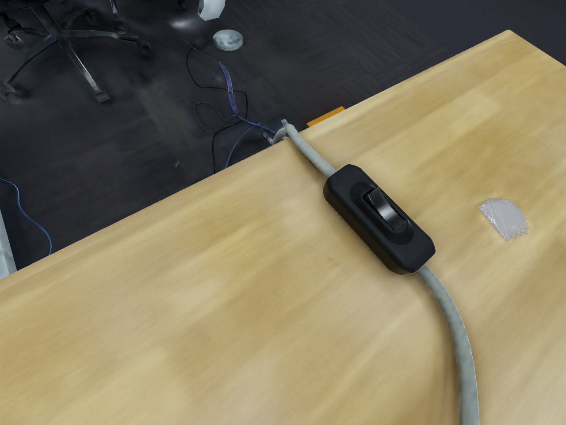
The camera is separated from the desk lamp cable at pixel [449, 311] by 106 mm.
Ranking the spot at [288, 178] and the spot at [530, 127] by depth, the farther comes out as the spot at [530, 127].
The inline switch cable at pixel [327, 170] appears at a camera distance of 130 mm.
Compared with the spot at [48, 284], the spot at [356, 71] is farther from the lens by 1216 mm.
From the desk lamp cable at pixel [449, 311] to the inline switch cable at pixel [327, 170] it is 89 mm.
